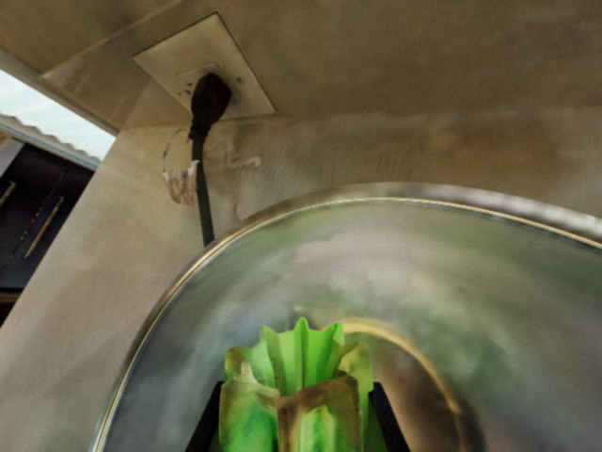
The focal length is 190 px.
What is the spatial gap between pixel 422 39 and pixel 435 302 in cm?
14.3

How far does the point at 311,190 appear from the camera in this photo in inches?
6.60

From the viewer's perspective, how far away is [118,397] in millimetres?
77

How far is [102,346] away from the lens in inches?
8.04

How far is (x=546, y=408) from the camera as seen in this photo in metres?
0.072

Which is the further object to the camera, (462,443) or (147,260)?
(147,260)

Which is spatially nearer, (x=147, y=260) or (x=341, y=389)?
(x=341, y=389)

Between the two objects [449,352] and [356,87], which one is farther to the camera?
[356,87]

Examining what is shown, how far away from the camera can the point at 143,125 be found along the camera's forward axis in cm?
32.7

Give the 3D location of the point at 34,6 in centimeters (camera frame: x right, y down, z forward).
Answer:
(-25.1, -20.7, 18.1)

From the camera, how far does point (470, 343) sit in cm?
8.9

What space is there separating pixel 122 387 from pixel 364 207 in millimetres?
119

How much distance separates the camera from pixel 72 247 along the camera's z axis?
0.300m

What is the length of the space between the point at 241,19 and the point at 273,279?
0.170m

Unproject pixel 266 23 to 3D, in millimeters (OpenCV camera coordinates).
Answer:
(-22, -132, 125)

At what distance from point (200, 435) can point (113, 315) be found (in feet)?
0.769

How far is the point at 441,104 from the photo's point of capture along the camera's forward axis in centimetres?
13.8
